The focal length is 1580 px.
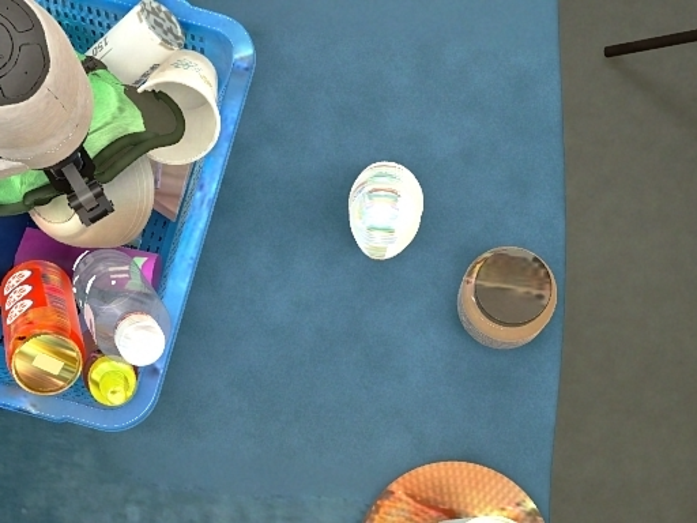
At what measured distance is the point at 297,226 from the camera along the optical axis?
1377mm

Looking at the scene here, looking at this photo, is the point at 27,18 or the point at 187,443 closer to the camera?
the point at 27,18

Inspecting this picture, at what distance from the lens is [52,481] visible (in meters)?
1.34

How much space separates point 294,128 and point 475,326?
24.6 centimetres

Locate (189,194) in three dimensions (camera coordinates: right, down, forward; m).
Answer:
(-0.135, -0.057, 1.348)

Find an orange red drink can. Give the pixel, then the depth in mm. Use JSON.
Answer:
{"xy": [48, 320], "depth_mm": 1223}

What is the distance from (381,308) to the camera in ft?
4.47

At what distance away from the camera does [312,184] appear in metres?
1.38

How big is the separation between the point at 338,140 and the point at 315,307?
149 millimetres

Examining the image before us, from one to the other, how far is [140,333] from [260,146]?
0.945 feet

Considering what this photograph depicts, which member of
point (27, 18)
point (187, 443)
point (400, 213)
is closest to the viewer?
point (27, 18)

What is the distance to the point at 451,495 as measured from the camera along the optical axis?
1.33 meters

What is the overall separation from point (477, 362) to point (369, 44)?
0.982 ft

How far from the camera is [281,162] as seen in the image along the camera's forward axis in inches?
54.64

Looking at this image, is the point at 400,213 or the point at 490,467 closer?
the point at 400,213

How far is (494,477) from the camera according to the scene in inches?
52.41

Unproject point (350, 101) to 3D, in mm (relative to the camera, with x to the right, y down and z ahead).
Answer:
(2, -141, 1398)

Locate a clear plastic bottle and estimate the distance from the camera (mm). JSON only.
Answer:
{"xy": [101, 282], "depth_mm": 1231}

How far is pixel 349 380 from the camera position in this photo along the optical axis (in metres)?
1.35
